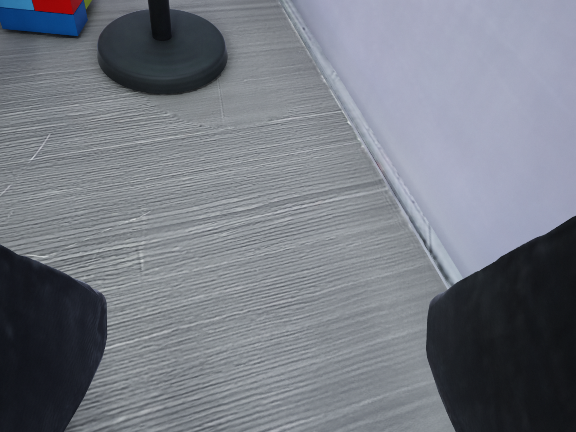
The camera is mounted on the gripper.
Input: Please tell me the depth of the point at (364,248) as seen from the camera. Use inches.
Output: 12.7 inches.
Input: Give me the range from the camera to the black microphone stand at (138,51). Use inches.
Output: 15.7 inches.
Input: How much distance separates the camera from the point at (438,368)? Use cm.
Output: 7.9 centimetres.
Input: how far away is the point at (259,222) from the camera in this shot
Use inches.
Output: 12.8 inches.
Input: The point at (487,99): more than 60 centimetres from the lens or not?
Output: No.
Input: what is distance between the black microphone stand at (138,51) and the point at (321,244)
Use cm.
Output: 22.7 centimetres.
